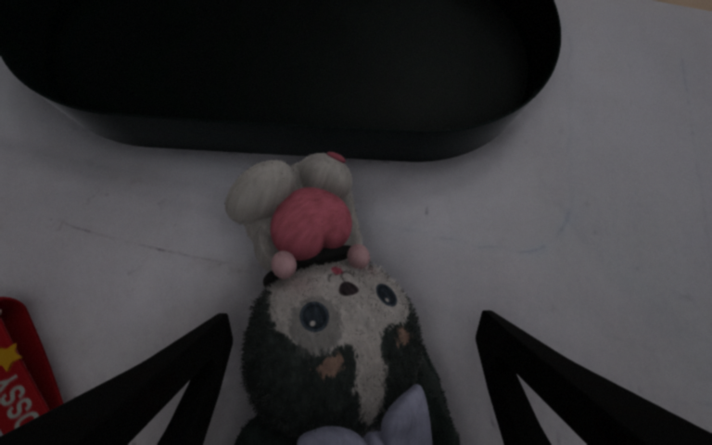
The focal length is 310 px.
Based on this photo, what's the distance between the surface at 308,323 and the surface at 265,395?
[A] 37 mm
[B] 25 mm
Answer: B
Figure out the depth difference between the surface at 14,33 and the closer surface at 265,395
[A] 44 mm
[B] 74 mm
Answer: B
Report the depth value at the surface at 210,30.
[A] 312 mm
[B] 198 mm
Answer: B
